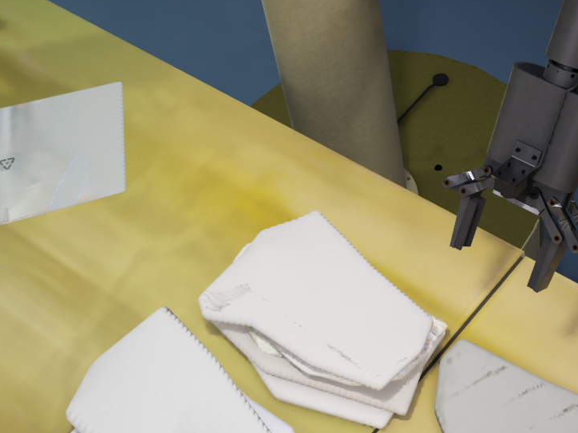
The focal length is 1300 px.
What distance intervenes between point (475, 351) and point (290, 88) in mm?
553

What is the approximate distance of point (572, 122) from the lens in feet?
3.90

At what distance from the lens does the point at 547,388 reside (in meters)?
1.39

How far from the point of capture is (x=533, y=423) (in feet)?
4.47

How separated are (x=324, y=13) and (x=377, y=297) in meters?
0.44

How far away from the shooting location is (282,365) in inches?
56.59

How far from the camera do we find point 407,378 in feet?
4.58

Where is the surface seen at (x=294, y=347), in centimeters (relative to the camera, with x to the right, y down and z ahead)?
(0.6, 13.9, 138.7)

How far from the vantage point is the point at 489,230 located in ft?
6.68

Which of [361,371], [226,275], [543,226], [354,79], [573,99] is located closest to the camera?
[573,99]

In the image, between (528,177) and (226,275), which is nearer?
(528,177)

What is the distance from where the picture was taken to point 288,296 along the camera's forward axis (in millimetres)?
1424

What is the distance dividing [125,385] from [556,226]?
0.49 metres

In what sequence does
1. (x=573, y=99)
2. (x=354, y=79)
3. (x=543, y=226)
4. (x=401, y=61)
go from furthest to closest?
(x=401, y=61), (x=543, y=226), (x=354, y=79), (x=573, y=99)

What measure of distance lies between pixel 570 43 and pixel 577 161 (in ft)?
0.36

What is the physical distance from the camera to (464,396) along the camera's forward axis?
1.40 meters

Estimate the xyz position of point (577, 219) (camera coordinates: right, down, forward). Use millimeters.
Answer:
(275, 3, 1240)

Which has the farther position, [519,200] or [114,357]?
[114,357]

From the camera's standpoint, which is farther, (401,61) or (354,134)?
(401,61)

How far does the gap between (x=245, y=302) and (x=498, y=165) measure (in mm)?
339

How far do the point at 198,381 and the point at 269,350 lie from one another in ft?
0.35

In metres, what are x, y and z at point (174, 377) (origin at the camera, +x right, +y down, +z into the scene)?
(-0.121, 0.171, 1.382)

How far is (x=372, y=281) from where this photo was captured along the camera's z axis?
142.2 centimetres
